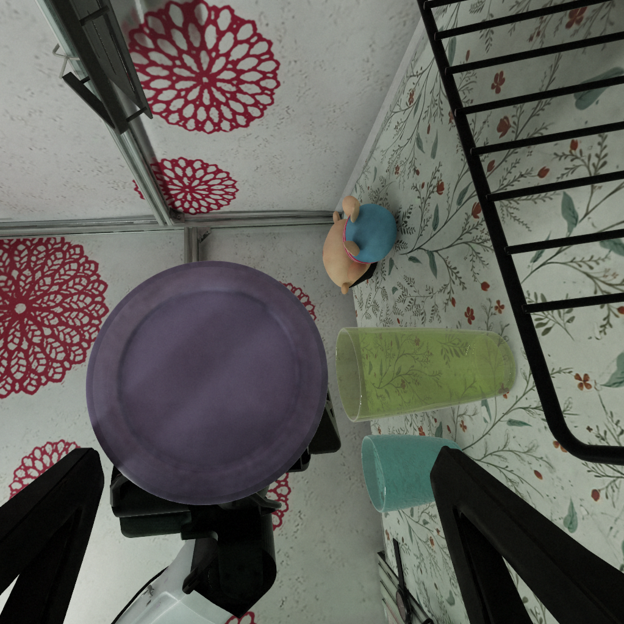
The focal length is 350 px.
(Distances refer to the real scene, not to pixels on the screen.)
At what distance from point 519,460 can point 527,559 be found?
1.007 ft

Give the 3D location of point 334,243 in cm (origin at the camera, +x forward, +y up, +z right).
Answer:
(58.6, 11.4, 3.4)

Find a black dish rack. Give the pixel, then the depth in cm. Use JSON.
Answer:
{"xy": [524, 316], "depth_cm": 14.4}

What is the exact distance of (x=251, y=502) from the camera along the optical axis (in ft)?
0.986

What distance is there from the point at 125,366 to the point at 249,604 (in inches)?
12.72

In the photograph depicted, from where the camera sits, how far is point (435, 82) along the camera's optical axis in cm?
40.8

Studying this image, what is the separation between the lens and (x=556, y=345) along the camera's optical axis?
28.3 centimetres

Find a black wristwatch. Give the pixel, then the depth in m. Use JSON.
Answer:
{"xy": [404, 609], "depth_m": 0.598}

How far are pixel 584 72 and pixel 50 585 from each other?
35.8cm

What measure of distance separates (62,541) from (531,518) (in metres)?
0.101

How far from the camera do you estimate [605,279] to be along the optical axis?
242 millimetres

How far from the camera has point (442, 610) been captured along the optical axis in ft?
1.624

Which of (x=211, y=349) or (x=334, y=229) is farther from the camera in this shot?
(x=334, y=229)

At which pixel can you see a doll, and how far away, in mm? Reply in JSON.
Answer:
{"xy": [346, 265], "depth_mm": 584}

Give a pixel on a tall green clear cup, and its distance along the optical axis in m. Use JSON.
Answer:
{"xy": [465, 369], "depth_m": 0.309}

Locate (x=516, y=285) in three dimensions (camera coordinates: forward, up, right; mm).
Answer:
(148, 11, 80)

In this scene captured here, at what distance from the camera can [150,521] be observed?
29.2 centimetres

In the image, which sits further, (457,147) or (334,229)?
(334,229)

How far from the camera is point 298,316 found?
97mm

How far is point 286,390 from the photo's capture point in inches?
3.70

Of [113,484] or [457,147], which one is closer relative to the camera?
[113,484]
